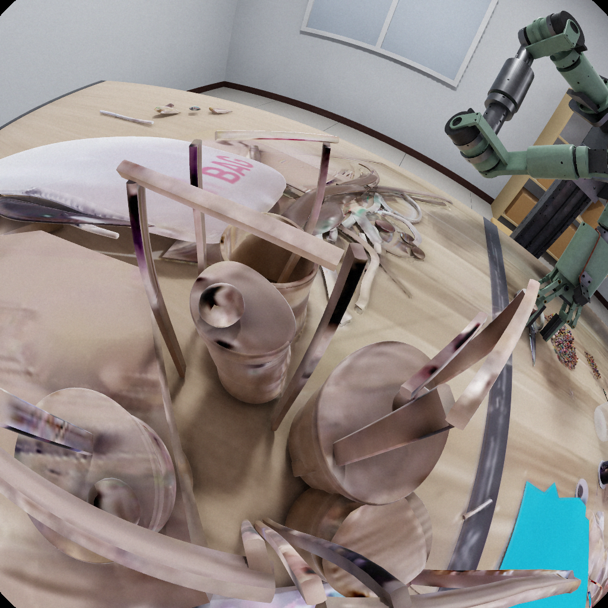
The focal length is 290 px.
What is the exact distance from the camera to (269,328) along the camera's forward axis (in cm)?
15.7

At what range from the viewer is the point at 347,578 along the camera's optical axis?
10.4cm

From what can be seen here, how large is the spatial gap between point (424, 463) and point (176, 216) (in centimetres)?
30.6

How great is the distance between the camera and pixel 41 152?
265 mm

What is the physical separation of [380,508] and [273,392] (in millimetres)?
130

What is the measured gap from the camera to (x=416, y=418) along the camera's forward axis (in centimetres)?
7.9

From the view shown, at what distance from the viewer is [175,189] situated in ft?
0.303

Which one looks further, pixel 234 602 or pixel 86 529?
pixel 234 602

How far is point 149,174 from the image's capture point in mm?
94

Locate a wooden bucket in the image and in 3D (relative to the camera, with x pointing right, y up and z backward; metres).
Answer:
(240, 333), at (-0.034, -0.016, -0.151)

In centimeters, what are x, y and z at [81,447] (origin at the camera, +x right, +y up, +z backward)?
(-9.5, -6.1, -8.6)

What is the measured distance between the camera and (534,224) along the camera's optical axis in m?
0.816

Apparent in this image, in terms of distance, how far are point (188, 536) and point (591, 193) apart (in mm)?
1216

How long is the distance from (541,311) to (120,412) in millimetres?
552

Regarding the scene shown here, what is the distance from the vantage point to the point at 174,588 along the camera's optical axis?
0.096 meters

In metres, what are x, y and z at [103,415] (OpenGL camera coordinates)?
(-0.098, -0.055, -0.110)

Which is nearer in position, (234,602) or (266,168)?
(234,602)

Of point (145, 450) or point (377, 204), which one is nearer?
point (145, 450)
